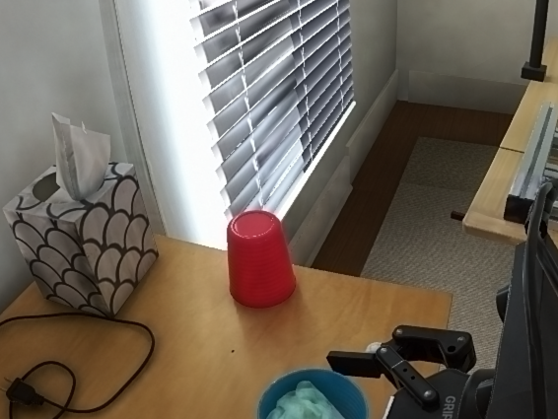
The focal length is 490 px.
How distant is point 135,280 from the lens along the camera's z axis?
0.550 m

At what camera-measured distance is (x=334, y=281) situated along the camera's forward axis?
1.758ft

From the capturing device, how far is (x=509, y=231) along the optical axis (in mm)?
620

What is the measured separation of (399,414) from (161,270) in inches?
14.58

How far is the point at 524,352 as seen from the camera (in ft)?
0.570

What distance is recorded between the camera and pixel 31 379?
44.5 centimetres

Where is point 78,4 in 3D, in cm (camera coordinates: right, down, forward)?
(-28.1, -27.1, 59.3)

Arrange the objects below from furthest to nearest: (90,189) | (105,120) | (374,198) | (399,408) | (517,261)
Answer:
(374,198) → (105,120) → (90,189) → (399,408) → (517,261)

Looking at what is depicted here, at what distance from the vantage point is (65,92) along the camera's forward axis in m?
0.615

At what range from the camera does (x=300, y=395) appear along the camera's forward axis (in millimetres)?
334

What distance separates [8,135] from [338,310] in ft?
1.453

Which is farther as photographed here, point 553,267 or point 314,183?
point 314,183

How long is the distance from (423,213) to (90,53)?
1.475 m

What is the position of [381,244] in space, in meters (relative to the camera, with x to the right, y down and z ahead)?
(0.361, 0.125, 1.718)

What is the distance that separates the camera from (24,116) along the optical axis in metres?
0.560

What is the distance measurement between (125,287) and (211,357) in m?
0.138

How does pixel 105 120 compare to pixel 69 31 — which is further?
pixel 105 120
